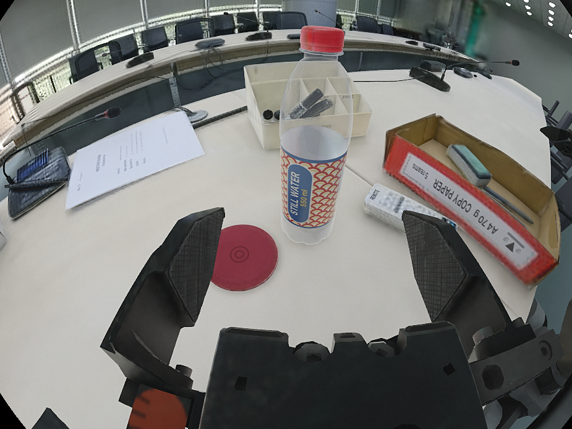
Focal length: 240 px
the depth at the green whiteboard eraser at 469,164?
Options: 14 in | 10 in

14 in

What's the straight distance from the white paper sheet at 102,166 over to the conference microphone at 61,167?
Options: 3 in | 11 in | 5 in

5 in

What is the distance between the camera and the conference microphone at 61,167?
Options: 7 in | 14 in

14 in

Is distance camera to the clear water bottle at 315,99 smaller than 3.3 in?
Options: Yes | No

No

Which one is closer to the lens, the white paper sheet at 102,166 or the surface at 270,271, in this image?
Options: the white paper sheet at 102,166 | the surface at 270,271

the surface at 270,271

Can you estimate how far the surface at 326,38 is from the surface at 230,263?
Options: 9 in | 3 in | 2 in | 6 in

9 in

